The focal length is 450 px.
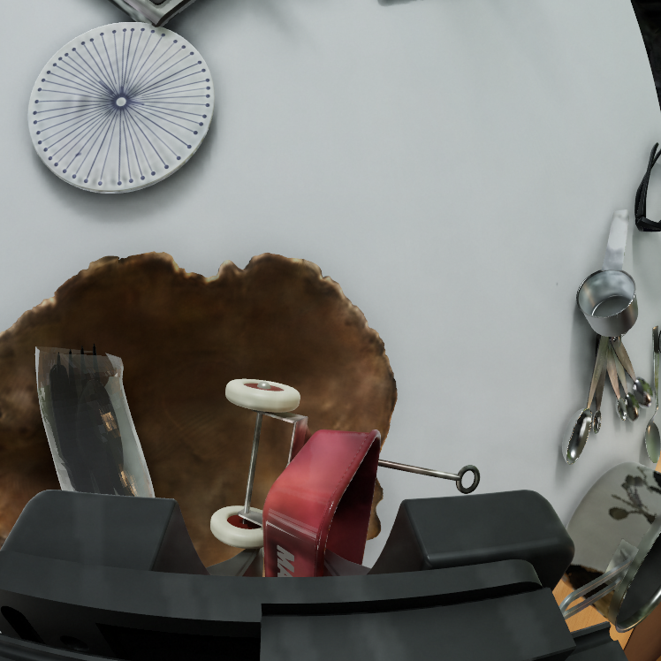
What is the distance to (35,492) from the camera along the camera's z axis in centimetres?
18.1

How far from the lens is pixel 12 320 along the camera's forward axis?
0.651 ft

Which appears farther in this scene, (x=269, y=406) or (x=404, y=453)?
(x=404, y=453)

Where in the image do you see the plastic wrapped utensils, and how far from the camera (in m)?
(72,381), 0.156 m

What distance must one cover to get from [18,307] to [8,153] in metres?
0.087

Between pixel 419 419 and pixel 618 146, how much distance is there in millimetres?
330

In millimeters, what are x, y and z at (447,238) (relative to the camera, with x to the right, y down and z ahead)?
(78, -62, 287)

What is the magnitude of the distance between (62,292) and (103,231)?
0.064 metres

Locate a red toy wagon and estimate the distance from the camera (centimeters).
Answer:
(333, 460), 11.5 centimeters

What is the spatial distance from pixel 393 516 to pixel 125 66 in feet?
1.113

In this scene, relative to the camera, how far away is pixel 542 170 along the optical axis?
311mm

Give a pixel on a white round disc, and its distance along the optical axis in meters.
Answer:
(100, 87), 0.191 meters

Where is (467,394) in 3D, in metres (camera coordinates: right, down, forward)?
(0.100, 0.045, 0.311)

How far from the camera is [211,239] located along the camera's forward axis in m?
0.234

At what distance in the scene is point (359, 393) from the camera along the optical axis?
23.4cm

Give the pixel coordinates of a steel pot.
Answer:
(629, 530)

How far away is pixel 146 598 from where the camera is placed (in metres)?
0.032

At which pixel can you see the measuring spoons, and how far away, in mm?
[611,356], 367 mm

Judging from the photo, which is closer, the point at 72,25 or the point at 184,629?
the point at 184,629

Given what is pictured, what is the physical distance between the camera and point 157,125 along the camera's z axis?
0.677 feet

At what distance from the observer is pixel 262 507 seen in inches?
9.95
